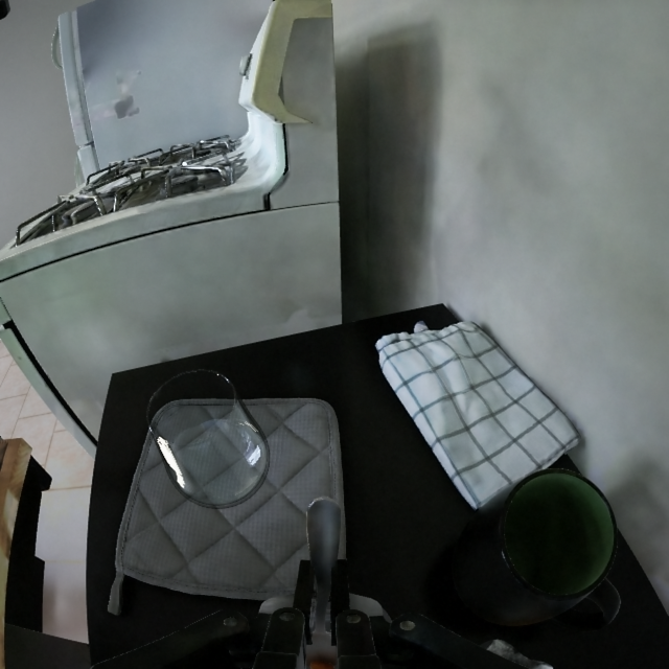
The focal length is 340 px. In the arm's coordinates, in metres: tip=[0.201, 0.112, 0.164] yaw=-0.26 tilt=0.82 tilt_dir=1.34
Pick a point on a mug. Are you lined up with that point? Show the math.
Mug: pixel (543, 564)
Where the gripper would land if it went straight down: (332, 600)
Offset right in the picture: about 0.175 m
Offset up in the picture: about 0.004 m
Picture right, in the arm's axes = (cos(yaw), sin(yaw)) = (cos(-0.26), sin(-0.26)) = (0.966, -0.257)
Picture up, in the arm's axes = (-sin(yaw), cos(yaw)) = (0.257, 0.966)
Move = offset right * picture right + offset up * picture up = 0.175 * (0.966, -0.257) + 0.004 * (0.257, 0.966) = (0.170, -0.041) m
New position = tip + move = (0.201, 0.112) + (0.170, -0.041) = (0.371, 0.071) m
Distance to move = sqrt(0.170^2 + (-0.041)^2) = 0.175 m
Lined up (within 0.02 m)? 0.175 >= 0.02, so no
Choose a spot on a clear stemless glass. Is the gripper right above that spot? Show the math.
Clear stemless glass: pixel (221, 477)
Where the gripper would land if it went straight down: (332, 600)
Offset right in the picture: about -0.076 m
Offset up in the picture: about 0.073 m
Picture right, in the arm's axes = (cos(yaw), sin(yaw)) = (cos(-0.26), sin(-0.26)) = (0.966, -0.257)
Picture up, in the arm's axes = (-sin(yaw), cos(yaw)) = (0.257, 0.966)
Move = offset right * picture right + offset up * picture up = -0.076 * (0.966, -0.257) + 0.073 * (0.257, 0.966) = (-0.055, 0.090) m
New position = tip + move = (0.201, 0.112) + (-0.055, 0.090) = (0.146, 0.202) m
Distance to move = sqrt((-0.055)^2 + 0.090^2) = 0.105 m
Lined up (within 0.02 m)? 0.105 >= 0.02, so no
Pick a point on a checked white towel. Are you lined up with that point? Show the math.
Checked white towel: pixel (484, 414)
Where the gripper would land if it went straight down: (332, 600)
Offset right in the picture: about 0.157 m
Offset up in the picture: about 0.169 m
Picture right, in the arm's axes = (cos(yaw), sin(yaw)) = (cos(-0.26), sin(-0.26)) = (0.966, -0.257)
Picture up, in the arm's axes = (-sin(yaw), cos(yaw)) = (0.257, 0.966)
Move = offset right * picture right + offset up * picture up = 0.157 * (0.966, -0.257) + 0.169 * (0.257, 0.966) = (0.195, 0.123) m
New position = tip + move = (0.201, 0.112) + (0.195, 0.123) = (0.396, 0.235) m
Distance to move = sqrt(0.195^2 + 0.123^2) = 0.231 m
Lined up (within 0.02 m)? 0.231 >= 0.02, so no
